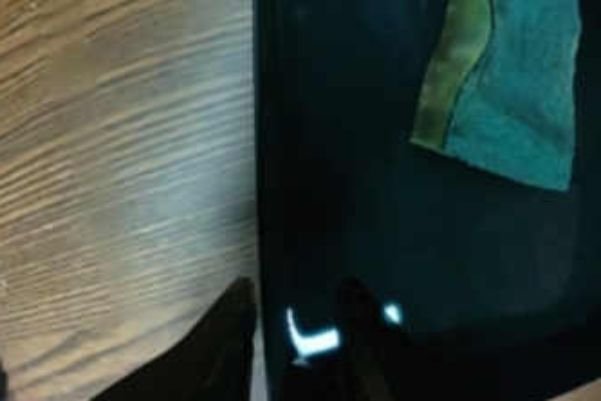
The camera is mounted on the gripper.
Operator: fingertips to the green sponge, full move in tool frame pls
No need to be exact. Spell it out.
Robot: Right by seven centimetres, up by four centimetres, forward by four centimetres.
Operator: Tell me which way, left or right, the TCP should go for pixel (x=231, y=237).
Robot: Left.
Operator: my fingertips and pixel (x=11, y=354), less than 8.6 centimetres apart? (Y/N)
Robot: N.
